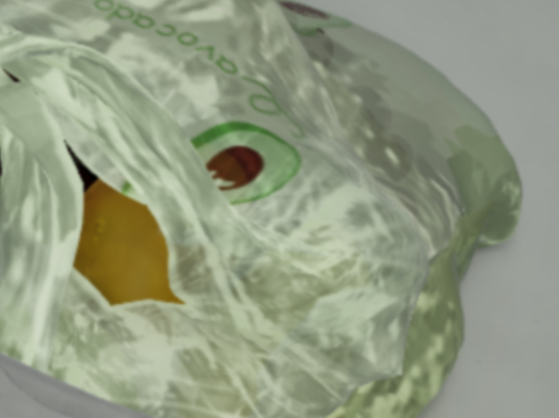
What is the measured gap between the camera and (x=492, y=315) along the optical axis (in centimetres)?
127.2

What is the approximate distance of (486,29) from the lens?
1.384 meters

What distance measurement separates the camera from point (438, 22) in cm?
138.5

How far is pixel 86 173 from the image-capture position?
4.166 ft

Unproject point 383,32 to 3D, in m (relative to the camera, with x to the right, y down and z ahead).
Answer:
(0.040, -0.069, 1.377)

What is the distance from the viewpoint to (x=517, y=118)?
4.424 ft

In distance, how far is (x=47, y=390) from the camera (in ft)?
2.478

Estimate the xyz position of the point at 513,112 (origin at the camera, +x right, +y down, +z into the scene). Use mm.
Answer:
(89, -37, 1350)

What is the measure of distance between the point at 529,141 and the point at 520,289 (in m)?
0.079

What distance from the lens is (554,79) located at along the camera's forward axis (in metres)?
1.366

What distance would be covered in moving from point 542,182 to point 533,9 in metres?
0.098

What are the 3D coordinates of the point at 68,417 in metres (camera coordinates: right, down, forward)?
(-0.045, 0.044, 0.750)

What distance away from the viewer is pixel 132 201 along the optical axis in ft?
3.967

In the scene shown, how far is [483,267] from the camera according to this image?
4.231 feet
